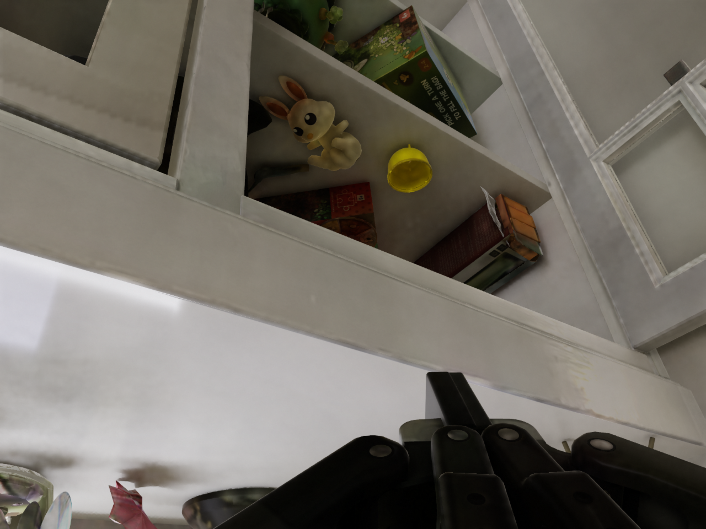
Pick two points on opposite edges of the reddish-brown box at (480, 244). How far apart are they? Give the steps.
True span: about 11.4 cm
Edge pixels: (458, 225), (516, 275)
Span in pixels = sqrt((516 - 458)^2 + (275 - 225)^2) = 77 px
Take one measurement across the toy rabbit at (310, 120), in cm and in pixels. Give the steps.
True span: about 12.8 cm
Edge pixels: (278, 79), (348, 168)
Span in pixels = sqrt((348 - 278)^2 + (168 - 79)^2) = 113 px
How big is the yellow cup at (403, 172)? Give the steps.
True span: about 5.7 cm
Edge pixels: (388, 182), (427, 159)
Span in pixels = sqrt((427 - 388)^2 + (182 - 159)^2) = 45 px
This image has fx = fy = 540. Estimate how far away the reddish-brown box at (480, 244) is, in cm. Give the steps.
Distance from the camera = focal length * true span / span in pixels = 540 * 11.4 / 77 = 79.9 cm
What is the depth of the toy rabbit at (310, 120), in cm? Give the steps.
Distance from the camera = focal length * true span / span in pixels = 540 * 12.8 / 113 = 61.2 cm
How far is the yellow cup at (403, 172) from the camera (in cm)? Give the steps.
Distance from the camera = focal length * true span / span in pixels = 540 * 5.7 / 45 = 68.4 cm
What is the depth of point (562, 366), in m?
0.45
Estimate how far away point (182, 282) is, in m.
0.26
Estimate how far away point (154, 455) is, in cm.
42.9
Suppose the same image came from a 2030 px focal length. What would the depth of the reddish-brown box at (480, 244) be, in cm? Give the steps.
Distance from the camera = focal length * true span / span in pixels = 2030 * 11.4 / 77 = 300.5 cm
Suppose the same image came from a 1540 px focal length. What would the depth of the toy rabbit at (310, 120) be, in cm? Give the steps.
Distance from the camera = focal length * true span / span in pixels = 1540 * 12.8 / 113 = 174.4 cm
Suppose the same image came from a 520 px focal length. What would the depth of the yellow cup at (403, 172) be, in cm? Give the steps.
Distance from the camera = focal length * true span / span in pixels = 520 * 5.7 / 45 = 65.9 cm
